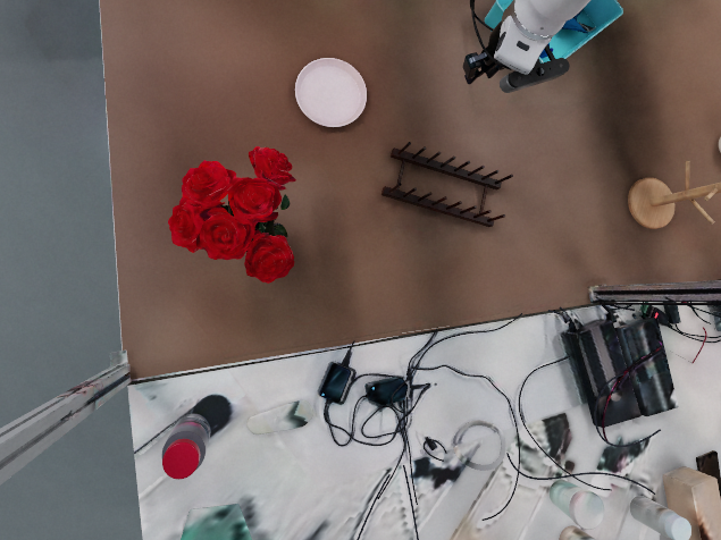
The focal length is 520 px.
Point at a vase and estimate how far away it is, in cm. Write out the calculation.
Pixel: (228, 239)
Opposite edges: (172, 212), (278, 215)
Size in pixels = √((278 − 172)² + (215 − 212)²) = 106 px
Actual size ≈ 18.5 cm
Distance = focal length × actual size / size in pixels = 520 × 18.5 / 106 = 90.8 cm
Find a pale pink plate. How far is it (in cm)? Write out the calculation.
Pixel: (340, 85)
Opposite edges: (295, 92), (366, 92)
Size in pixels = 366 − 295 = 71 px
Actual size ≈ 18.2 cm
Distance = focal length × actual size / size in pixels = 520 × 18.2 / 71 = 133.3 cm
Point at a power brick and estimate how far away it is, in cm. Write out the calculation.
Pixel: (338, 372)
Opposite edges: (327, 399), (341, 365)
Size in pixels = √((341 − 327)² + (399 − 365)²) = 37 px
Actual size ≈ 8.1 cm
Distance = focal length × actual size / size in pixels = 520 × 8.1 / 37 = 113.8 cm
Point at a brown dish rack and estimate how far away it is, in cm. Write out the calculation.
Pixel: (410, 157)
Opposite edges: (439, 212), (453, 166)
Size in pixels = √((453 − 439)² + (212 − 166)²) = 48 px
Actual size ≈ 12.6 cm
Distance = focal length × actual size / size in pixels = 520 × 12.6 / 48 = 136.5 cm
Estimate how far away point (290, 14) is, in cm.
134.1
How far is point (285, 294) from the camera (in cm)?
123.1
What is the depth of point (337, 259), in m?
1.27
